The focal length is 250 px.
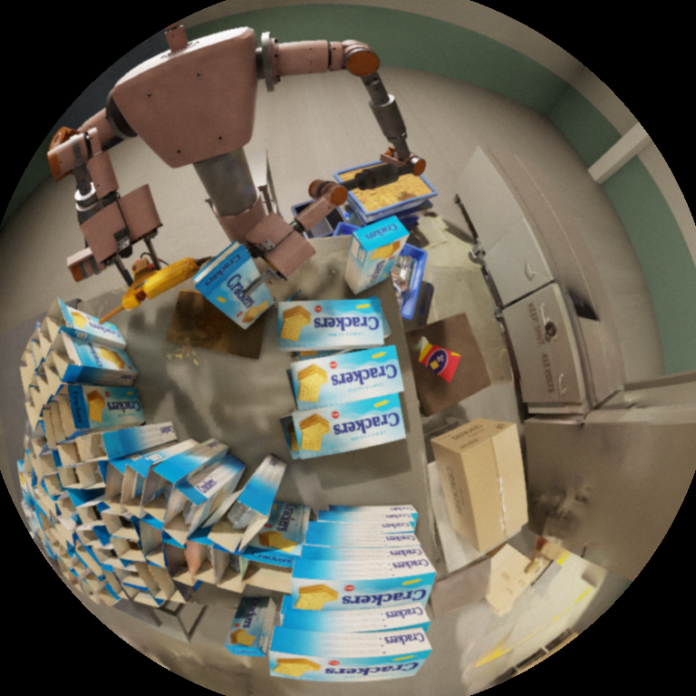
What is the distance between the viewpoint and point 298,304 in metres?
0.59

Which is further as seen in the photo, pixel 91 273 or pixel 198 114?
pixel 91 273

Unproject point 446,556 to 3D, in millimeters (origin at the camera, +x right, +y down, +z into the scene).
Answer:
(437, 928, 800)

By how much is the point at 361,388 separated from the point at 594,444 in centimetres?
129.6

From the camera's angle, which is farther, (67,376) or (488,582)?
(488,582)

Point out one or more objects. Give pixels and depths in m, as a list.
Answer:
- cracker box (319, 385): 0.560 m
- brown shipping carton (484, 453): 0.650 m
- brown square slab (464, 382): 0.928 m

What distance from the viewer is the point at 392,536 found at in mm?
452

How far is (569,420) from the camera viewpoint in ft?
3.35

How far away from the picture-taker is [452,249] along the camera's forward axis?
169.6 centimetres

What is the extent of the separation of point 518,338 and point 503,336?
267 mm

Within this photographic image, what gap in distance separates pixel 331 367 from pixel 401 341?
0.24 m

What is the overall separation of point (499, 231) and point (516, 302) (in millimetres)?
476

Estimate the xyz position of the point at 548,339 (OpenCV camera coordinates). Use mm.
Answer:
(1112, -48, 1102)

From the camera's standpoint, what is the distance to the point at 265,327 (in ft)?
2.25

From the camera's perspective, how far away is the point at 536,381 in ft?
4.07

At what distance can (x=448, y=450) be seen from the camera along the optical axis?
73.6 cm

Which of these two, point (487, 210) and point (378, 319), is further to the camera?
point (487, 210)

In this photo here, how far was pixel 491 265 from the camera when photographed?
4.885ft
